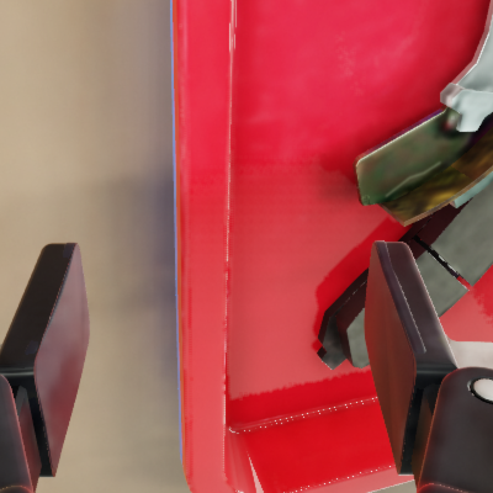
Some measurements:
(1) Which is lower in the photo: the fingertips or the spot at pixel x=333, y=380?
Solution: the spot at pixel x=333, y=380
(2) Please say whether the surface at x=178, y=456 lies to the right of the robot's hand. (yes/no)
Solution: no
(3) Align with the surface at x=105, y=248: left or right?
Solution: left
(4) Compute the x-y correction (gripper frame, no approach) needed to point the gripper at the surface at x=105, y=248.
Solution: left by 0.044 m / down by 0.051 m
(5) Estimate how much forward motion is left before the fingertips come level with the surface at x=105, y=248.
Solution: 0.098 m
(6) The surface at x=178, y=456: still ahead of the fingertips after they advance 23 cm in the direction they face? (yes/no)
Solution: no
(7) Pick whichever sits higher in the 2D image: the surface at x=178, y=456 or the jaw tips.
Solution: the jaw tips
